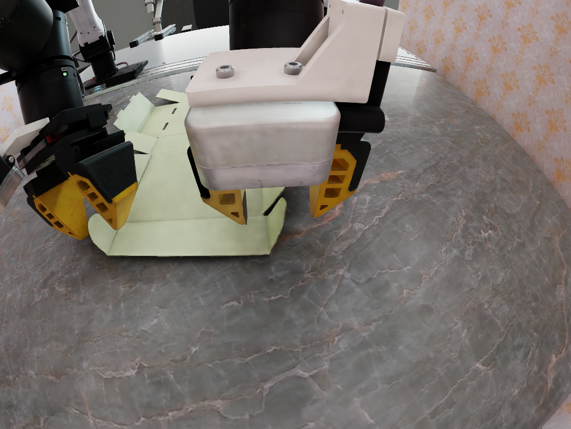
Query: Answer this for the image: pixel <47, 114> closer to the camera than pixel <498, 163>?
Result: yes
Query: Answer this for the image: pixel <240, 259> closer to the camera than pixel <559, 195>?
Result: yes
Query: Answer this for the image: pixel <159, 113> closer to the camera than pixel <30, 145>?
Result: no
Query: What is the depth value of pixel <499, 42>, in inches? Leave out the unit.
Result: 12.3
Query: I want to know how far pixel <30, 145> is from pixel <159, 113>. Answer in inches. Leave out the unit.
Result: 9.6
Query: What is the true 3D distance from pixel <240, 259> to pixel <498, 163>, in inches? Leave out the unit.
Result: 15.4
